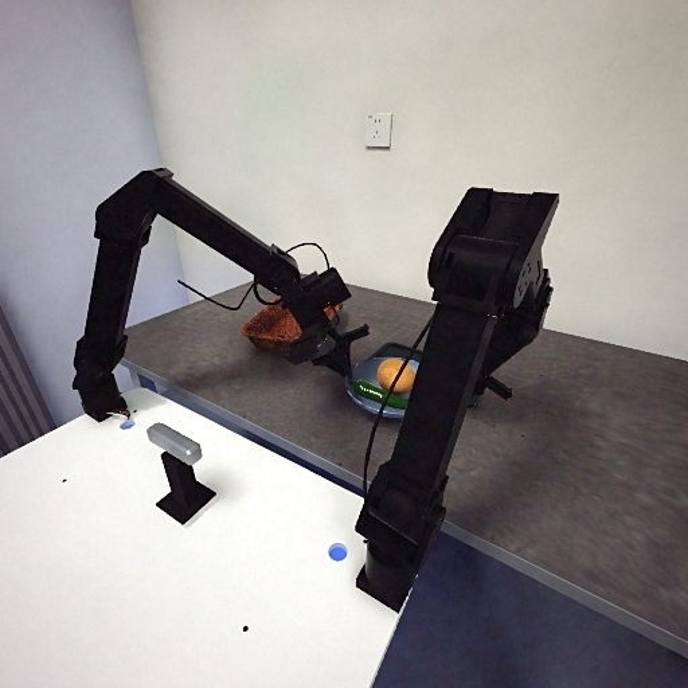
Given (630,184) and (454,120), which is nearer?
(630,184)

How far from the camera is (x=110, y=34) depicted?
1390mm

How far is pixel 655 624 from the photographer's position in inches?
16.24

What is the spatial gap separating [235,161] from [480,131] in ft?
3.074

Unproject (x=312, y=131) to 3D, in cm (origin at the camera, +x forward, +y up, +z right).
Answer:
(122.8, 71.3, -10.6)

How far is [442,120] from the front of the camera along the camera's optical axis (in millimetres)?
1011

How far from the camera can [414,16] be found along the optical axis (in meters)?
0.951

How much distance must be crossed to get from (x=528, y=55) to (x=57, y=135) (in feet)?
5.101

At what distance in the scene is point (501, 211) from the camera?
376 millimetres

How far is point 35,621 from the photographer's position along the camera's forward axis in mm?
403

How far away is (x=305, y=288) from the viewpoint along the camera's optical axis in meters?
0.645

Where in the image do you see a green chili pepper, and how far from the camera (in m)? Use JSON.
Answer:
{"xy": [363, 390], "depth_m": 0.694}

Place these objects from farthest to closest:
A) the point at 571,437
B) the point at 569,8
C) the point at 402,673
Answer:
the point at 402,673
the point at 569,8
the point at 571,437

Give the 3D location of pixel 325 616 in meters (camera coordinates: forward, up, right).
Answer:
(0.413, -0.306, -0.020)

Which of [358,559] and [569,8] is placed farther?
[569,8]

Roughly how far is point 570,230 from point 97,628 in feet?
3.898

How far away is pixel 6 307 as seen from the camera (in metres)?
1.344

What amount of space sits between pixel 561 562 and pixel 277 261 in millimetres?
591
